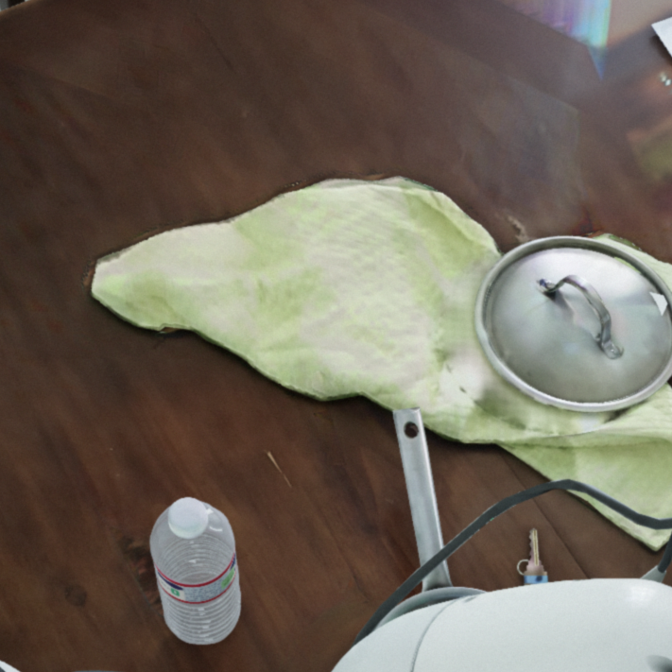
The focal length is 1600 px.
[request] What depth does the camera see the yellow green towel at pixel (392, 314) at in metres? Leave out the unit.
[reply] 1.47
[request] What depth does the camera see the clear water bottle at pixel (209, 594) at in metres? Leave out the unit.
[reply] 1.23
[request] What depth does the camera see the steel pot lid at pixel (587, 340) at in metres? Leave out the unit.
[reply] 1.46
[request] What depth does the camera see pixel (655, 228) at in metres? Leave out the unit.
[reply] 1.55
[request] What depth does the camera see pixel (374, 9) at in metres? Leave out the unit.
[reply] 1.69
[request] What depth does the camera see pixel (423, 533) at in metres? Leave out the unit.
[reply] 1.28
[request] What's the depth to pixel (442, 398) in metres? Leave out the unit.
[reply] 1.43
